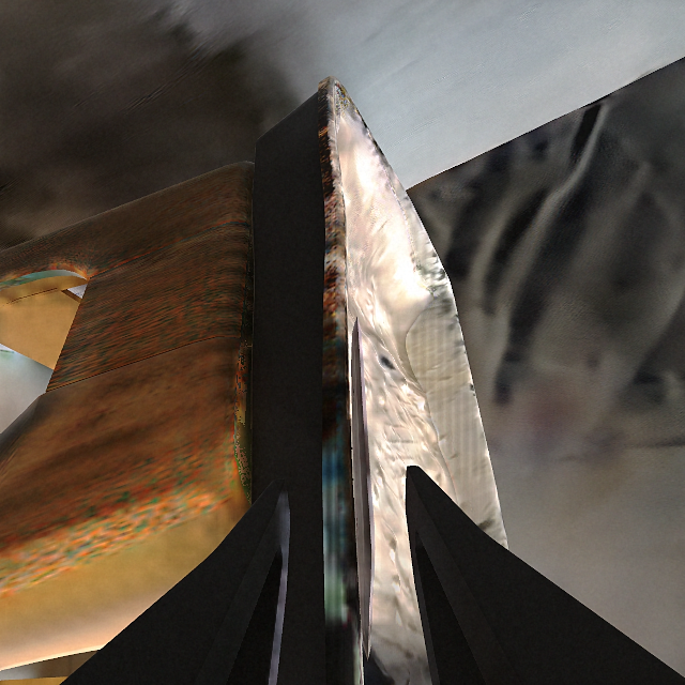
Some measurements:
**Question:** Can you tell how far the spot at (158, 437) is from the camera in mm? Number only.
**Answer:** 180

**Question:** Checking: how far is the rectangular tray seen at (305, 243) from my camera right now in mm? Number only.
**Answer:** 219

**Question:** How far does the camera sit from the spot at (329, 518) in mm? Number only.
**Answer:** 140

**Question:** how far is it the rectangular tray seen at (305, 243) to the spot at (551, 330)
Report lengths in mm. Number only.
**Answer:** 532

